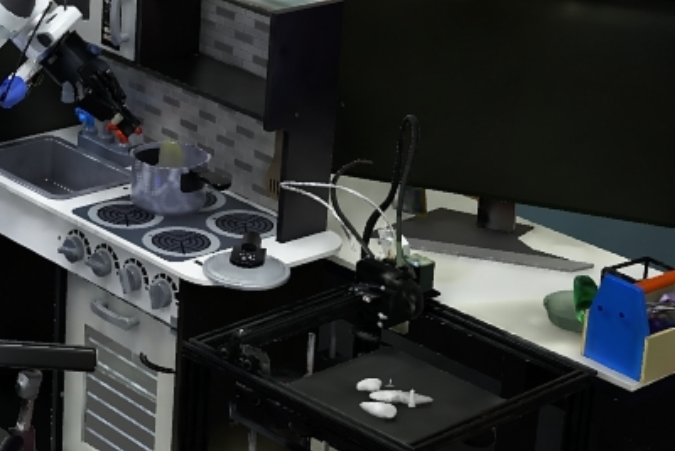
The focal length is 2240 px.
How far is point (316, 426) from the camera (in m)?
3.12
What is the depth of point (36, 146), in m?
3.79
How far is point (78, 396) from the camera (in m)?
3.59
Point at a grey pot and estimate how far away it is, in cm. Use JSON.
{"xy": [172, 174], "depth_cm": 345.4}
